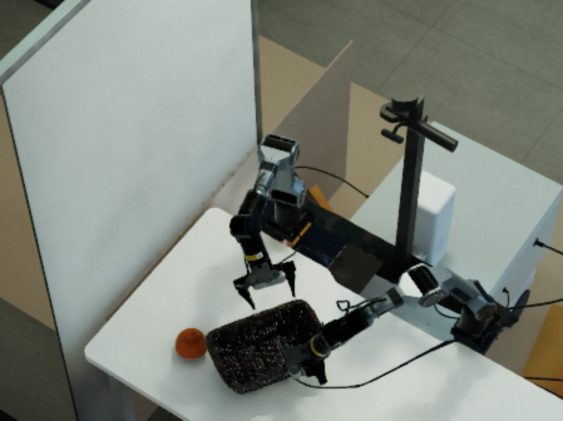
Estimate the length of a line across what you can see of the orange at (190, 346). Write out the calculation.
Real span: about 8.5 cm
Edge pixels: (190, 328), (190, 359)
Span in pixels = 359 - 328 = 31 px
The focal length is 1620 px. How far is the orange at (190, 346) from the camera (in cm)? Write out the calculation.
Depth = focal length * real span / span in pixels = 1620 * 8.5 / 31 = 444.2 cm
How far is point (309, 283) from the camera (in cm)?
448.1
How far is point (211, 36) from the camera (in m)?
4.276
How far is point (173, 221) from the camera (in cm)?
459.4
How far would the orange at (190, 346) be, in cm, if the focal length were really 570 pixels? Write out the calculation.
Depth = focal length * real span / span in pixels = 570 * 8.5 / 31 = 156.3 cm
